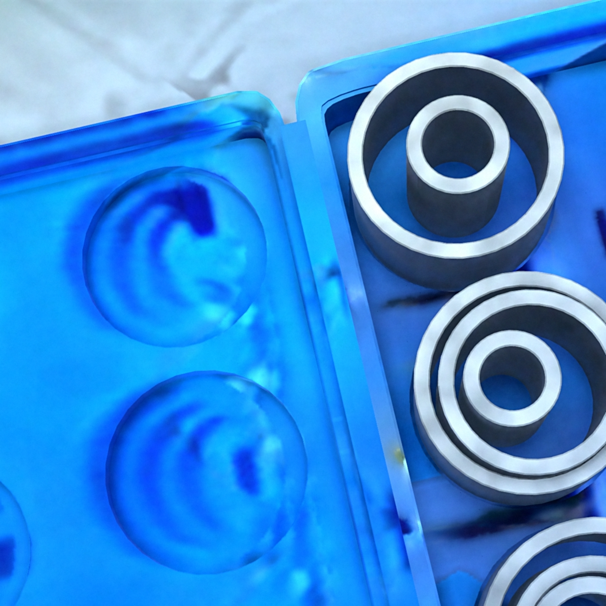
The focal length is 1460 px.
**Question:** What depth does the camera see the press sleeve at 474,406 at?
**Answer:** 48.9 centimetres

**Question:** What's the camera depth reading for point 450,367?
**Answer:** 49.9 centimetres

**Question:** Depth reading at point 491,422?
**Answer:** 48.9 centimetres

